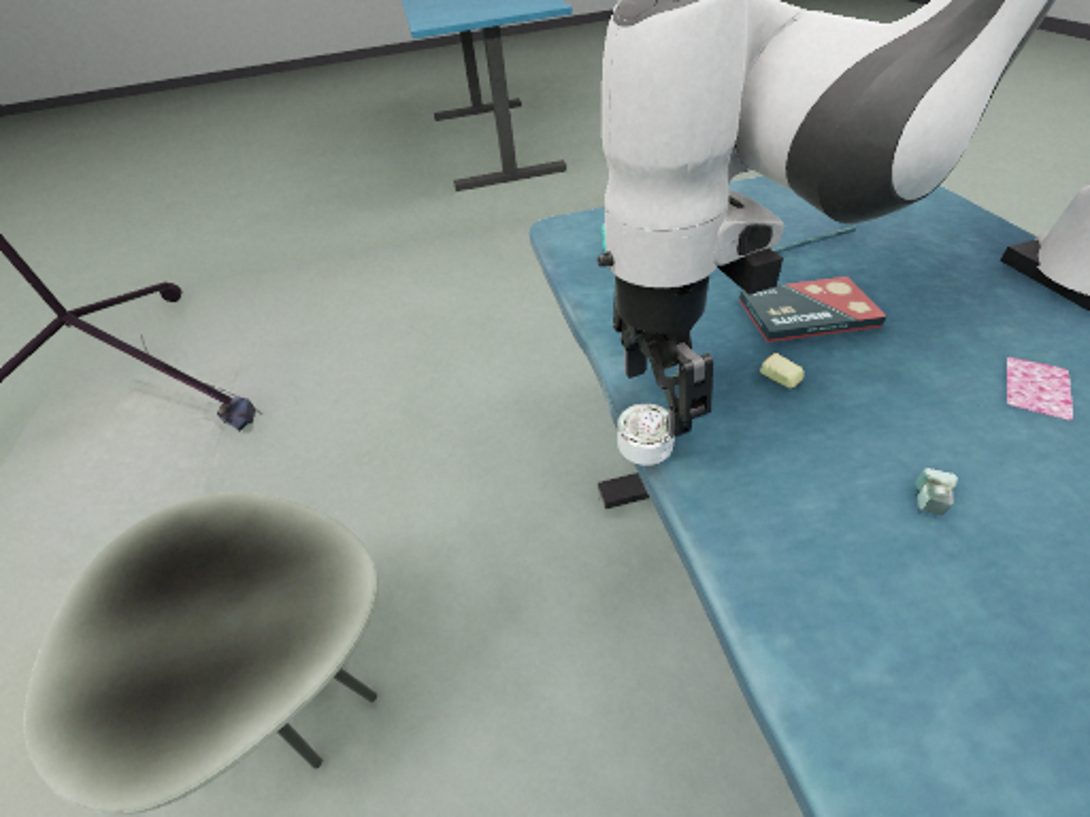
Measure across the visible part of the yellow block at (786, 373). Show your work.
Physical size ≈ 4.6 cm
Edge pixels: (764, 360), (800, 381)
Apparent size = √((800 − 764)² + (381 − 360)²) = 42 px
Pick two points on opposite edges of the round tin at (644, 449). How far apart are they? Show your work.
Physical size ≈ 5.1 cm
Edge pixels: (619, 447), (670, 453)
Apparent size = √((670 − 619)² + (453 − 447)²) = 51 px
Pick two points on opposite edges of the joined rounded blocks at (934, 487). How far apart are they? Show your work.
Physical size ≈ 3.9 cm
Edge pixels: (930, 512), (938, 470)
Apparent size = √((938 − 930)² + (512 − 470)²) = 43 px
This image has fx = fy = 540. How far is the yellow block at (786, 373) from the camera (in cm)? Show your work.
Distance from the camera = focal length × physical size / apparent size = 540 × 4.6 / 42 = 59.1 cm
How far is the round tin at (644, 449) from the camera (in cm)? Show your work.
Distance from the camera = focal length × physical size / apparent size = 540 × 5.1 / 51 = 54.0 cm
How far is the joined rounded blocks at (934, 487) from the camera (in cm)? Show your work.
Distance from the camera = focal length × physical size / apparent size = 540 × 3.9 / 43 = 49.0 cm
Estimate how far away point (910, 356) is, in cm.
64.6
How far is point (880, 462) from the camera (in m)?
0.543
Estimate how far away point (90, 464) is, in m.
1.661
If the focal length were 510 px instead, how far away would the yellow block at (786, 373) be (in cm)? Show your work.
Distance from the camera = focal length × physical size / apparent size = 510 × 4.6 / 42 = 55.9 cm
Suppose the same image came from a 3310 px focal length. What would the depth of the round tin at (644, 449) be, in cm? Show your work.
Distance from the camera = focal length × physical size / apparent size = 3310 × 5.1 / 51 = 331.0 cm
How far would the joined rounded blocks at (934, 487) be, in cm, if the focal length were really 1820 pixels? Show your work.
Distance from the camera = focal length × physical size / apparent size = 1820 × 3.9 / 43 = 165.1 cm
